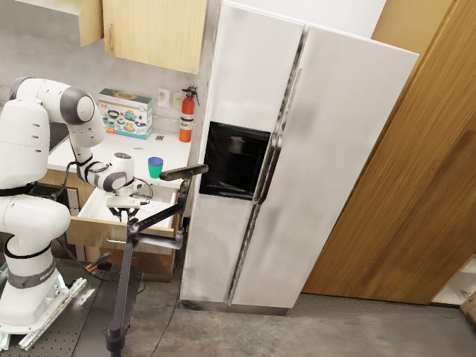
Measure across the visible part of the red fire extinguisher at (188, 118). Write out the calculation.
Physical size ~ 36.2 cm
Opposite edges: (187, 142), (191, 86)
Apparent size = sqrt((191 - 187)**2 + (142 - 86)**2) = 56 px
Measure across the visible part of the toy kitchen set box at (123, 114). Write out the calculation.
Physical size ~ 25.9 cm
Opposite edges: (120, 134), (128, 93)
Apparent size = sqrt((128 - 120)**2 + (134 - 93)**2) = 42 px
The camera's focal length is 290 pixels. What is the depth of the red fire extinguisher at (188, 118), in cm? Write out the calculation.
Depth = focal length * physical size / apparent size = 290 * 36.2 / 56 = 187.5 cm
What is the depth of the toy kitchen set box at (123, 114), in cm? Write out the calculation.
Depth = focal length * physical size / apparent size = 290 * 25.9 / 42 = 178.8 cm
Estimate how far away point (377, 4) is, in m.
1.665
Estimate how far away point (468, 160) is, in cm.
160.4
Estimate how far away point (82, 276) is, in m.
1.108
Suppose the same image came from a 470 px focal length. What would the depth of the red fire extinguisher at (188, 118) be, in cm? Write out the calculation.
Depth = focal length * physical size / apparent size = 470 * 36.2 / 56 = 303.8 cm
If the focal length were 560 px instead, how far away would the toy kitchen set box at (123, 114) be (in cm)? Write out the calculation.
Depth = focal length * physical size / apparent size = 560 * 25.9 / 42 = 345.3 cm
